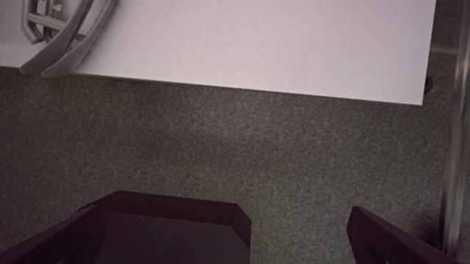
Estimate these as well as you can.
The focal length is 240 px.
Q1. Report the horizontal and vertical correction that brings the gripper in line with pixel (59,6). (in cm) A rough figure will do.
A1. left: 22 centimetres; up: 8 centimetres

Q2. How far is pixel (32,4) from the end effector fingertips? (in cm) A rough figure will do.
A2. 37 centimetres

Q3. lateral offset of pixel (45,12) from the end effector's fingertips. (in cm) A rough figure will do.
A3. left: 24 centimetres

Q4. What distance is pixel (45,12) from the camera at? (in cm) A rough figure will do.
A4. 30 centimetres

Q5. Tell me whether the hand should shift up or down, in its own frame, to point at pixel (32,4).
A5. up

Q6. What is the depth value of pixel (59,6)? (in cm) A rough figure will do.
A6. 30 centimetres

